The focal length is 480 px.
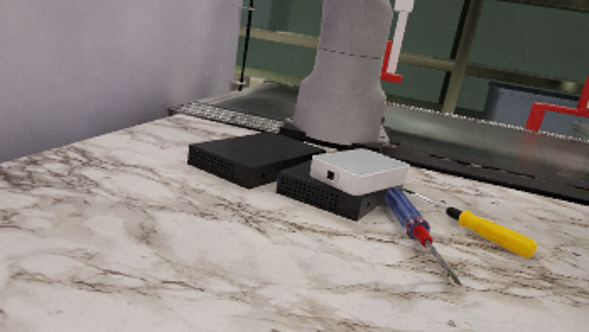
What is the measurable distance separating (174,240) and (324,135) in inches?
16.62

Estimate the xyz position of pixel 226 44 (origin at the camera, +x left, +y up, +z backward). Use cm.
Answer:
(15.1, 27.0, -106.9)

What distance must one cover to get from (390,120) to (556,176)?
0.368 m

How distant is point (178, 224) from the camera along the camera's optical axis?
42.0 centimetres

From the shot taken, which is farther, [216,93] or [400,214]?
[216,93]

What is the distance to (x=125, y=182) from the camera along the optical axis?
494 mm

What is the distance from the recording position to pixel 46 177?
1.555 ft

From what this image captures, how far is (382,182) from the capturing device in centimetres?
51.3

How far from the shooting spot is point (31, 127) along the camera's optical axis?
57.3 centimetres

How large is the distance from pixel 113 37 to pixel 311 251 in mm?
468

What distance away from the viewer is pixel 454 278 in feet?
1.245

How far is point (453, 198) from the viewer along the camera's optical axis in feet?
2.033

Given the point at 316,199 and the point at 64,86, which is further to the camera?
the point at 64,86

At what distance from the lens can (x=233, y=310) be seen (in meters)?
0.312

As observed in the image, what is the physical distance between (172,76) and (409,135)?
0.470m

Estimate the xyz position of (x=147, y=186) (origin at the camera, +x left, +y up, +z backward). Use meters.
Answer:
(0.154, -0.021, -0.495)

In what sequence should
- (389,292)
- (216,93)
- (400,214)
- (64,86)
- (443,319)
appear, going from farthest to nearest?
(216,93)
(64,86)
(400,214)
(389,292)
(443,319)
